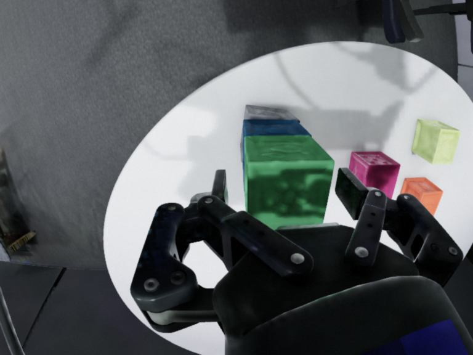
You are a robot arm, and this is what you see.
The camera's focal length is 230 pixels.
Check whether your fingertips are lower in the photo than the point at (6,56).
yes
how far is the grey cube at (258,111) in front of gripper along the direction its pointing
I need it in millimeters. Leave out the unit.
96
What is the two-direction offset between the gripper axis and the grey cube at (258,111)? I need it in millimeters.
left by 9, then up by 26
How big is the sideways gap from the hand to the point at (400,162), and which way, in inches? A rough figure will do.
right by 9
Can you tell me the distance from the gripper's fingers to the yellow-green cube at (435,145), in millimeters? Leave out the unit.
259
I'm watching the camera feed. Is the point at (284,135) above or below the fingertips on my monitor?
above
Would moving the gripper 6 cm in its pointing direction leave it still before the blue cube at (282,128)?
no
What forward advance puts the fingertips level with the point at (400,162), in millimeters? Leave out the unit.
129
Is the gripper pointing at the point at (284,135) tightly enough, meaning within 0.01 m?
no
